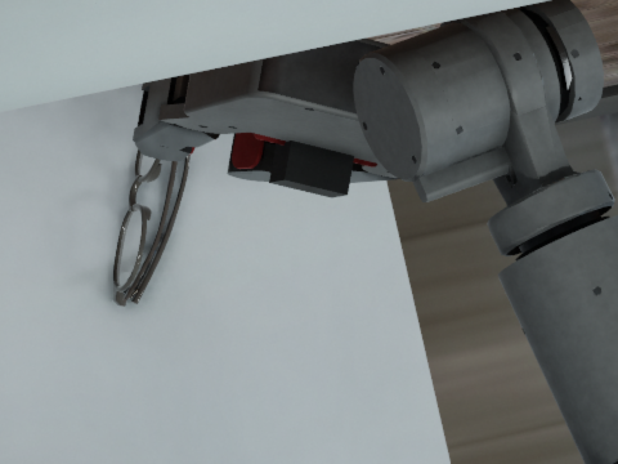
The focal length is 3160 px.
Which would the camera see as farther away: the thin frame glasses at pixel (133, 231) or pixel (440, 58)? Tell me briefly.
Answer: My answer is the thin frame glasses at pixel (133, 231).
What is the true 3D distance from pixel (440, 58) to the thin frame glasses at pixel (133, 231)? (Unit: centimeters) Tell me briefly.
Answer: Around 55cm.
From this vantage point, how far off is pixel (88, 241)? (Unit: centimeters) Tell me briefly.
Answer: Looks like 204cm.
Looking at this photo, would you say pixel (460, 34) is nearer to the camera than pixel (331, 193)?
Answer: Yes.
